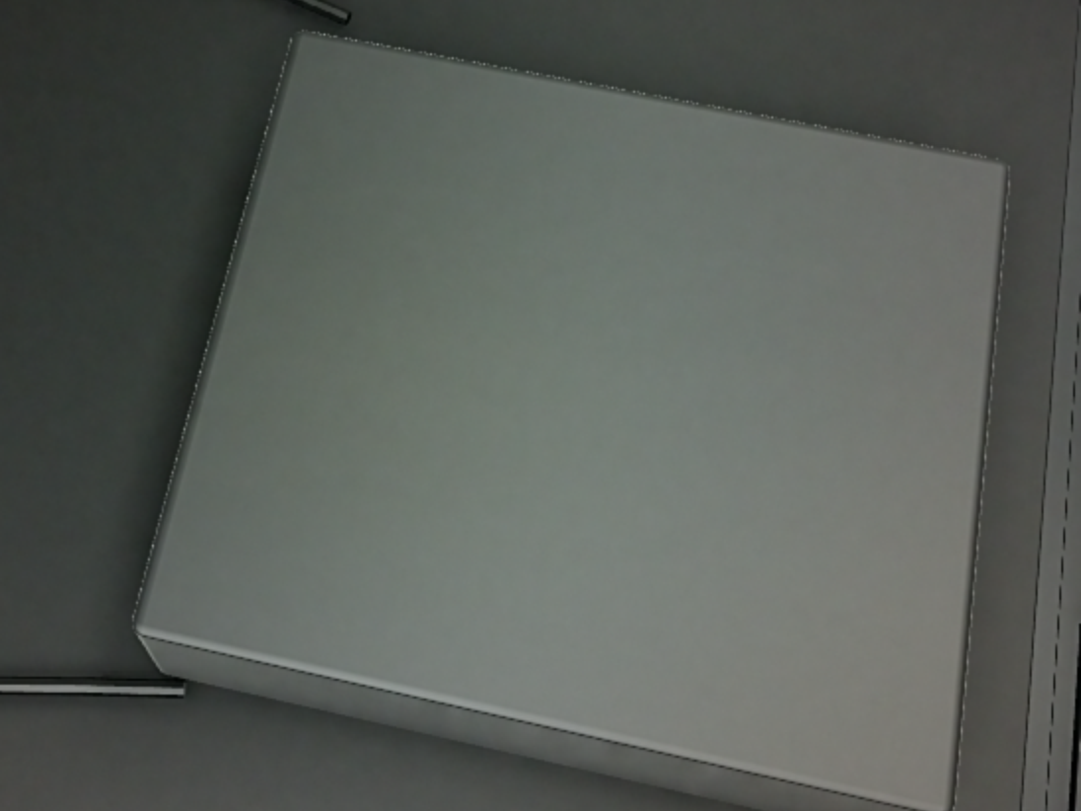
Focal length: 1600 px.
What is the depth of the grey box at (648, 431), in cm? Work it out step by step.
Actual size ≈ 25.9 cm
Edge pixels: (211, 332), (980, 507)
Apparent size = √((980 − 211)² + (507 − 332)²) = 789 px
Depth = focal length × actual size / apparent size = 1600 × 25.9 / 789 = 52.5 cm
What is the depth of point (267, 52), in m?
0.667
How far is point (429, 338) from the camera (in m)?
0.544
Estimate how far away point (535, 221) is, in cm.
55.9
